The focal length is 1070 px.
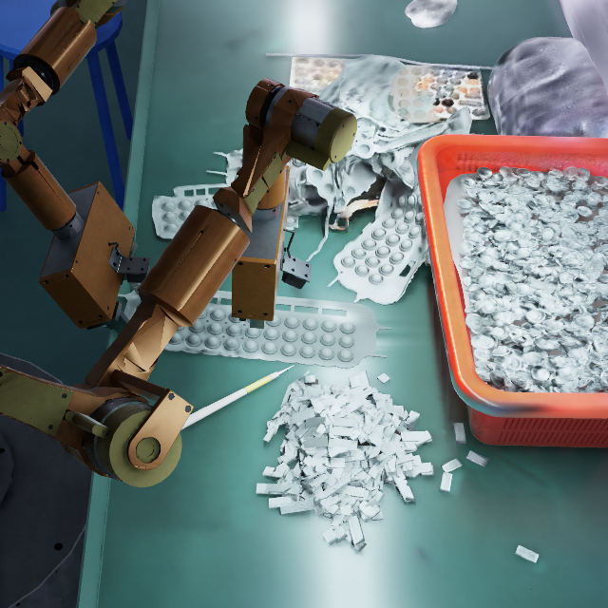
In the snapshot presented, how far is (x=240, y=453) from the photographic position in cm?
119.9

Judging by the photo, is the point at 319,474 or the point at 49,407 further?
the point at 319,474

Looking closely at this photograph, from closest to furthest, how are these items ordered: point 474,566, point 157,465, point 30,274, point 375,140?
point 157,465 < point 474,566 < point 375,140 < point 30,274

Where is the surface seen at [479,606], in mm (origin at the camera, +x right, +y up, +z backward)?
(178, -306, -1084)

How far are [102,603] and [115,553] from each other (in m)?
0.057

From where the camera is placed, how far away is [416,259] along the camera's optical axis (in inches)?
55.41

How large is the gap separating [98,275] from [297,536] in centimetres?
36.6

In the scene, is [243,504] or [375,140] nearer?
[243,504]

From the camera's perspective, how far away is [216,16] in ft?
6.012

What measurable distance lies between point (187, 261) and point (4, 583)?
2.588 feet

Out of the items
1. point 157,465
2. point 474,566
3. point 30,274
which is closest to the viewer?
point 157,465

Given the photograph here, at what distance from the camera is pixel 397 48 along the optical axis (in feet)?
5.884

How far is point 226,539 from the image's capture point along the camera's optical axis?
112.2 cm

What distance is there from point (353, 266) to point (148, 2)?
73.0cm

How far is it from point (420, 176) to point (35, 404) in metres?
0.687

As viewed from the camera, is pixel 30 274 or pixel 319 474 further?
pixel 30 274

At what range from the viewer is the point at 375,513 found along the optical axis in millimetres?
1145

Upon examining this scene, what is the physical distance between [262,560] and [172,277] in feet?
1.145

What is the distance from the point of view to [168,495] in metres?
1.155

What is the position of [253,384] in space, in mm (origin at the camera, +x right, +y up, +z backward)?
(-60, -95, -1262)

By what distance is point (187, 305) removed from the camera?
0.923 m

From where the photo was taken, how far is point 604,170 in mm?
1429

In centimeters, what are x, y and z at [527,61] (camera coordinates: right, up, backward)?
(34.1, 37.0, -163.2)
